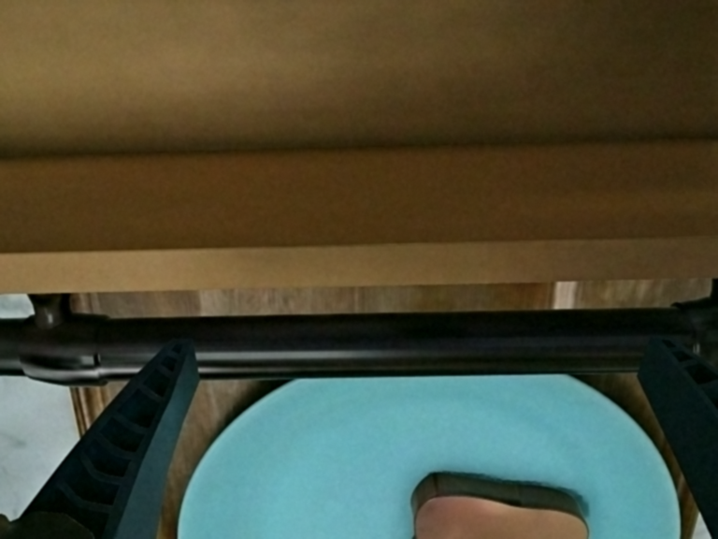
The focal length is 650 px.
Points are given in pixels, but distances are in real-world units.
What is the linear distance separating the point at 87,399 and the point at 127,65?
0.162 meters

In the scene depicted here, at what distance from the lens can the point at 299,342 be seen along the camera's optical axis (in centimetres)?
21.3

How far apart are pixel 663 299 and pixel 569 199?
0.431 ft

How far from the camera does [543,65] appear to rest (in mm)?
239

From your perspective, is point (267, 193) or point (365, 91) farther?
point (365, 91)

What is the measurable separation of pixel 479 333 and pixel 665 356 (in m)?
0.094

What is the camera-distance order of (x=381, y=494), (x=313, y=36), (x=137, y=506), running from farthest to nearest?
1. (x=381, y=494)
2. (x=313, y=36)
3. (x=137, y=506)

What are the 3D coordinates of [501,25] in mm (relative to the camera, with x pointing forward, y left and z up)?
(234, -52, 88)

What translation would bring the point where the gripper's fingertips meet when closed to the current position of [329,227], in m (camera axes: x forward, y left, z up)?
(0.036, 0.020, 0.022)

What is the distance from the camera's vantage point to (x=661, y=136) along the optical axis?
0.250m

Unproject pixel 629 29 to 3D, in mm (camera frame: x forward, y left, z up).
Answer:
(234, -98, 87)

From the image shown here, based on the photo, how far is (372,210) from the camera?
0.187m

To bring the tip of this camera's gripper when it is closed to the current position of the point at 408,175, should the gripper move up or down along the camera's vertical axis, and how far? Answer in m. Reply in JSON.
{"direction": "up", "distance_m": 0.043}

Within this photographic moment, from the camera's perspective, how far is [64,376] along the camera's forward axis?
216 millimetres

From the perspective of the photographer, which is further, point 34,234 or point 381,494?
point 381,494

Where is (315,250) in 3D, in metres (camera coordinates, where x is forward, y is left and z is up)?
(0.165, 0.011, 0.005)

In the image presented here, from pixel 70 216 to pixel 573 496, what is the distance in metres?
0.279

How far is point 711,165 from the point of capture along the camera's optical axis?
218 mm

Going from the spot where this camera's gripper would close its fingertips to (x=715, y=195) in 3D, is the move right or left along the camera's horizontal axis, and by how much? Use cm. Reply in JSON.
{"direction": "right", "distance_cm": 9.3}

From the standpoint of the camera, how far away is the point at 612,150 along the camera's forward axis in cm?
23.9

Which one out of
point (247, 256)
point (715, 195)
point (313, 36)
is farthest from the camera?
point (313, 36)

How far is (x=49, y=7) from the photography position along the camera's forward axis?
233mm

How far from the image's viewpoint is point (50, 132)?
0.251 m

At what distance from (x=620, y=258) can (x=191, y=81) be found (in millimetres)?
166

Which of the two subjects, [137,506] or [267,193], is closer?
[137,506]

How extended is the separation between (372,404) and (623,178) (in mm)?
162

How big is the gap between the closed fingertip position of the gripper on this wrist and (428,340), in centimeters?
7.4
